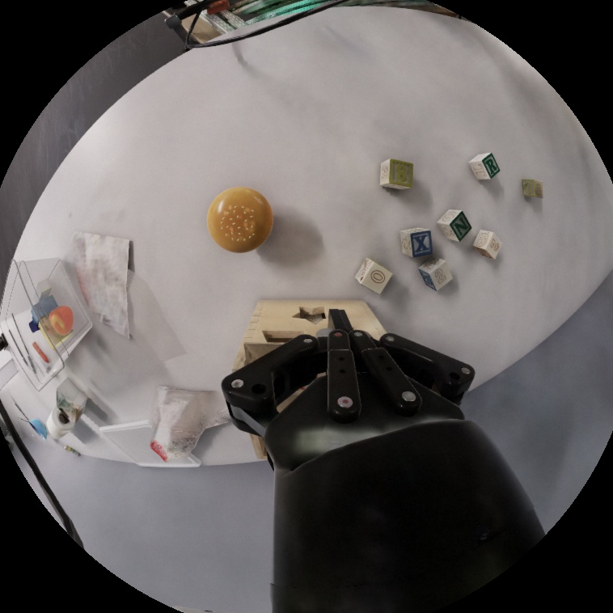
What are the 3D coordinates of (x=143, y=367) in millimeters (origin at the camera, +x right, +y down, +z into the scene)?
(-301, 113, 335)

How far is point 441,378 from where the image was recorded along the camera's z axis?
92 millimetres

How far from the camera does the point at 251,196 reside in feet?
0.655

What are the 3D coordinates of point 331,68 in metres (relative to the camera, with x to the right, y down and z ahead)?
(0.030, -0.299, 0.171)

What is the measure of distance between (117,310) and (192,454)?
0.412 m

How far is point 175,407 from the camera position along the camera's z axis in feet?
1.180

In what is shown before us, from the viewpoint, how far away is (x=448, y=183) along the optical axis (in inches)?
9.22

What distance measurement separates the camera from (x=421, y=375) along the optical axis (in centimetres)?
12.0

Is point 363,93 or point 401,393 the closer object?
point 401,393

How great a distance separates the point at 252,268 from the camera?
275 mm

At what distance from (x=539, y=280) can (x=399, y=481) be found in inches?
21.65

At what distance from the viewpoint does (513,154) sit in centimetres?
20.3

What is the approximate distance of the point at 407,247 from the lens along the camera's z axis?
0.253m

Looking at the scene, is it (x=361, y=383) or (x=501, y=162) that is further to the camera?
(x=501, y=162)

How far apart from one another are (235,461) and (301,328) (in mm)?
469

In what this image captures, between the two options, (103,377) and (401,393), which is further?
(103,377)

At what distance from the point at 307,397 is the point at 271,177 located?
0.240 metres
